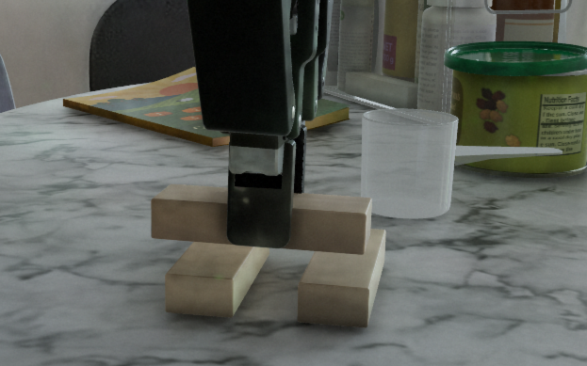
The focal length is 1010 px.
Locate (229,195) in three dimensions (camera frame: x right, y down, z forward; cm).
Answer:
(-2.2, 0.4, 34.1)

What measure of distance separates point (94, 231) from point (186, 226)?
11.9cm

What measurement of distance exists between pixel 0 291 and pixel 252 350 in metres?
0.110

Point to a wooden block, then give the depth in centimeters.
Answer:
(314,217), 34.3 centimeters

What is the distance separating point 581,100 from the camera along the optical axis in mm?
582

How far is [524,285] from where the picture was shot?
15.75 inches

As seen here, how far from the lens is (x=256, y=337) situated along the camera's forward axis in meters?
0.341

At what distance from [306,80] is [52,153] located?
0.305 metres

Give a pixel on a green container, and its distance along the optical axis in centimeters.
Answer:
[533, 54], 61.1 centimeters

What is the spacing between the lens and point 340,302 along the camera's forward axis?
1.140 ft

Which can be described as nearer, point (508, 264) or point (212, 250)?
point (212, 250)

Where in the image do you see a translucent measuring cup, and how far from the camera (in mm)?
(391, 151), 479 mm

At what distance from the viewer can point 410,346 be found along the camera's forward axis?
0.336 m

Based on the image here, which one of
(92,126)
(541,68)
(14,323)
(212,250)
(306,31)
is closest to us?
(306,31)

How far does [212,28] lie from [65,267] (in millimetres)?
160

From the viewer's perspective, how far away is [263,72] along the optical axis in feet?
0.964

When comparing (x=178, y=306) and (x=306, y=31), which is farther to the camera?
(x=178, y=306)

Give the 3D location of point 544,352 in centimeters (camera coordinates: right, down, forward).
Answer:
(8.3, 5.6, 33.5)

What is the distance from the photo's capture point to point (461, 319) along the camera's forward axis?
362 mm

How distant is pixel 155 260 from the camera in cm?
42.0
